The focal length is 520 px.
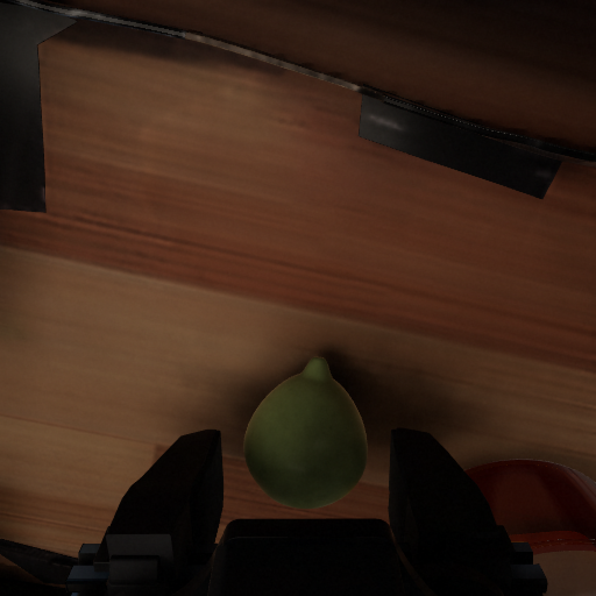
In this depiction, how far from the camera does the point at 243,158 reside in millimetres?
138

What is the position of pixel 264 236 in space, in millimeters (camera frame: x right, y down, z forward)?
(-9, -17, 146)

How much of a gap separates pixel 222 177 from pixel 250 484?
10.5cm

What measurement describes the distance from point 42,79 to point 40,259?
0.048 m

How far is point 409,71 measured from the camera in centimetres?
12.9

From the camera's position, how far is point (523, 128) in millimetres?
134

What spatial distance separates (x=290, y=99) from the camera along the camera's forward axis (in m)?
0.132

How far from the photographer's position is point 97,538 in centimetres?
19.1

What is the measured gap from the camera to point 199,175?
0.140 m

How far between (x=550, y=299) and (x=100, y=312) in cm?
13.2

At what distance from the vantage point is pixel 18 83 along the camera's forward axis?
0.131 metres

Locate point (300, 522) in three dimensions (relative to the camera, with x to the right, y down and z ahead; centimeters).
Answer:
(0.0, 3.6, 8.4)

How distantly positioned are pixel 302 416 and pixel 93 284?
0.234 ft

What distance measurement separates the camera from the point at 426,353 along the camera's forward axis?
0.160 metres

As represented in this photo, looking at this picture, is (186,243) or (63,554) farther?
(63,554)

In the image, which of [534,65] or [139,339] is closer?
[534,65]

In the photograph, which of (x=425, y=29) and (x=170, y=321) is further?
(x=170, y=321)
